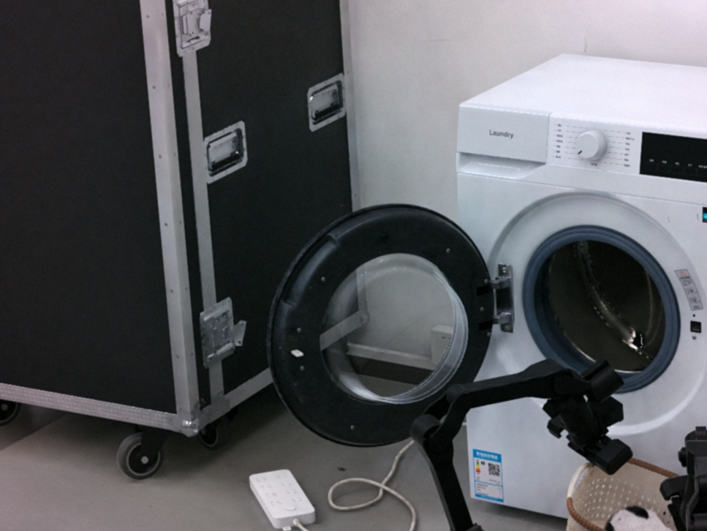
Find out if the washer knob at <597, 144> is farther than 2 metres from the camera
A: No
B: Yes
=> B
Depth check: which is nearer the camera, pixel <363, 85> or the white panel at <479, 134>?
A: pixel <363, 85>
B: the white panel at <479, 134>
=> B
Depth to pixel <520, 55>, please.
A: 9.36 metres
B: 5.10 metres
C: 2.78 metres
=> B
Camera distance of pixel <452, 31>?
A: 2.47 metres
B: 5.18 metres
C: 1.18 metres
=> B
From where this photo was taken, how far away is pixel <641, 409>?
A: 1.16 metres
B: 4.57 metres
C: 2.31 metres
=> B
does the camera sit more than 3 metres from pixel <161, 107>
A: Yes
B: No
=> A
